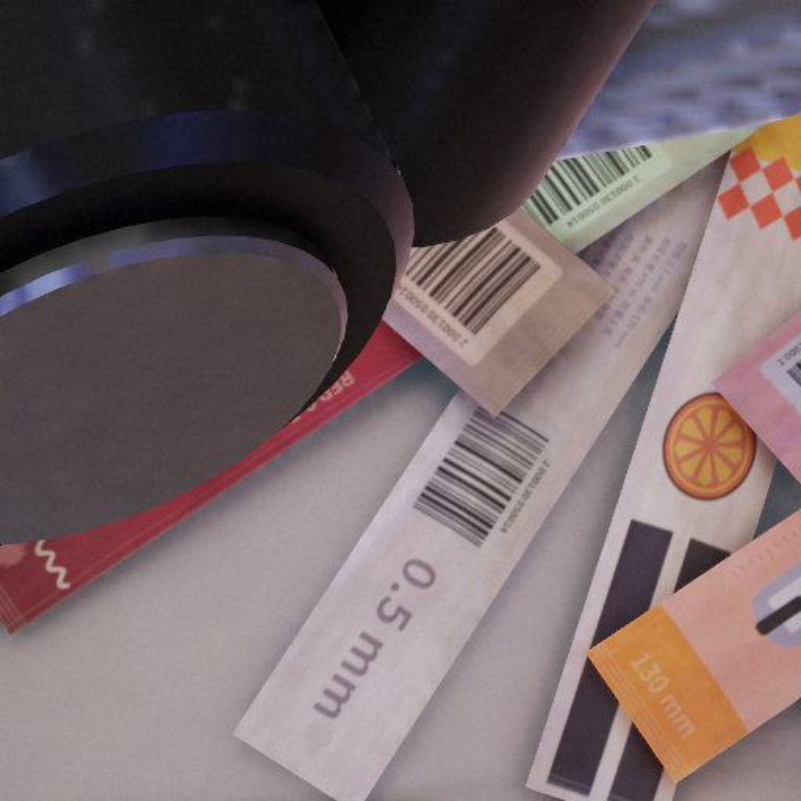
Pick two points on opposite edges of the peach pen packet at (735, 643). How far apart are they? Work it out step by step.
Physical span ≈ 2.8 cm
Opposite edges: (693, 581), (780, 711)
Span in pixels = √((780 − 693)² + (711 − 581)²) = 156 px
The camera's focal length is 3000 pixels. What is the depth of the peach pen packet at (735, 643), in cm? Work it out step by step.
Depth = focal length × physical span ÷ span in pixels = 3000 × 2.8 ÷ 156 = 53.8 cm
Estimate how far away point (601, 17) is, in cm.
29.7
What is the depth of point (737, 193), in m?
0.57
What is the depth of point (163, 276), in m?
0.25
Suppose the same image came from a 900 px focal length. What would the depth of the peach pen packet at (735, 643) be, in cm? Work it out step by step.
Depth = focal length × physical span ÷ span in pixels = 900 × 2.8 ÷ 156 = 16.2 cm
